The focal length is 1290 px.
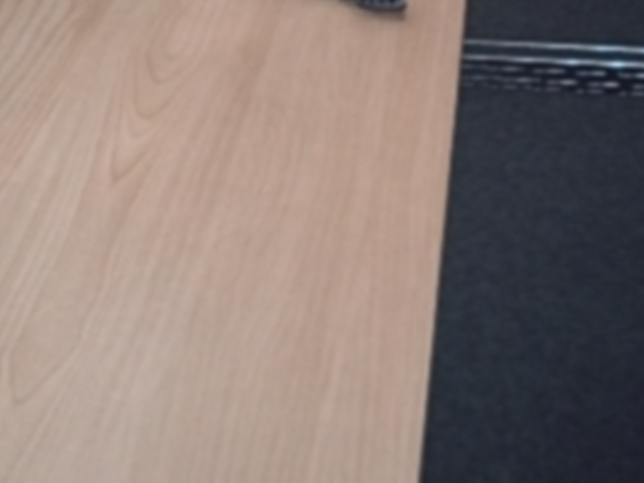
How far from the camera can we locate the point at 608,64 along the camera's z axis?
1.699 meters

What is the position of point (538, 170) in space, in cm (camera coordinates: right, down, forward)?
(27.2, -8.9, 160.6)

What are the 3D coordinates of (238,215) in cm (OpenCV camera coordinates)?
(-3.4, -1.1, 52.8)

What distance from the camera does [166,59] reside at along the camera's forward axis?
0.624 m

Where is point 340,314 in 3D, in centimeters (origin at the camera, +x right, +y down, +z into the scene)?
(0.7, 2.7, 48.0)

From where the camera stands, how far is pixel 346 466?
425mm

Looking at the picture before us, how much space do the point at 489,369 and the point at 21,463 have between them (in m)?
0.951

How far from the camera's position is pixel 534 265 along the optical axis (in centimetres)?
146.7

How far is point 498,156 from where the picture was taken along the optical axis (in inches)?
64.31

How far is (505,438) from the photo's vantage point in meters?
1.271

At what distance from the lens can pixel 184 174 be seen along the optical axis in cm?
55.2

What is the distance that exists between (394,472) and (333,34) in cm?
27.6

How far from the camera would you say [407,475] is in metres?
0.421

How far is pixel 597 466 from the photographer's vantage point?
123.7cm
